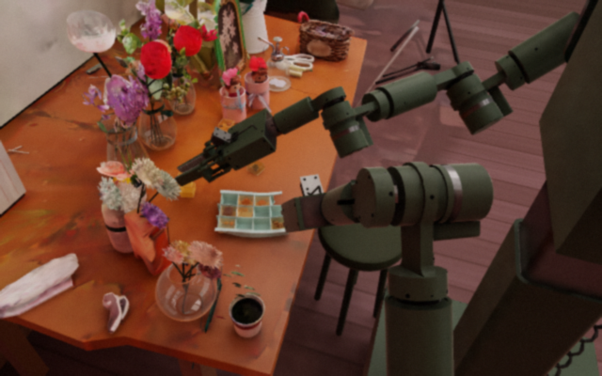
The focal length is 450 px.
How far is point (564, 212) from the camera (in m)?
0.551
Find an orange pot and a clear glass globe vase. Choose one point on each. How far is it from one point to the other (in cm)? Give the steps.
Orange pot: pixel (140, 226), depth ≈ 72.9 cm
Clear glass globe vase: pixel (174, 295), depth ≈ 70.3 cm
Offset in the image plane ≈ 12.2 cm
Depth offset = 72.9 - 70.3 = 2.6 cm
Straight-line distance = √(offset in the image plane² + depth offset²) = √(12.2² + 2.6²) = 12.5 cm
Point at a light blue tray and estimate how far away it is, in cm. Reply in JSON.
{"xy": [248, 226], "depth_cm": 91.1}
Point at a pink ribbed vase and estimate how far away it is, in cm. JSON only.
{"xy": [117, 200], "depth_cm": 72.1}
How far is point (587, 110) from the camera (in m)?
0.561
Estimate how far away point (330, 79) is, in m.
1.348
